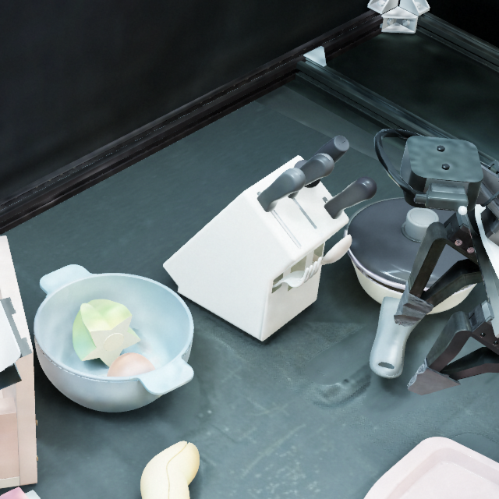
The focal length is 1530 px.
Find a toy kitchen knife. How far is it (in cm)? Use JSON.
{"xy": [325, 163], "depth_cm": 113.4}
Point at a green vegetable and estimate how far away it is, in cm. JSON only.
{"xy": [112, 335], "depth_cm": 116.3}
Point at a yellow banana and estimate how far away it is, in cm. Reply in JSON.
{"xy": [172, 463], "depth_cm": 107.2}
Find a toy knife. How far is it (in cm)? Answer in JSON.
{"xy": [272, 196], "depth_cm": 113.9}
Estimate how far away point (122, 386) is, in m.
1.108
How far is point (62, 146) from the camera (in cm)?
135.4
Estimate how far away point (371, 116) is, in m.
1.486
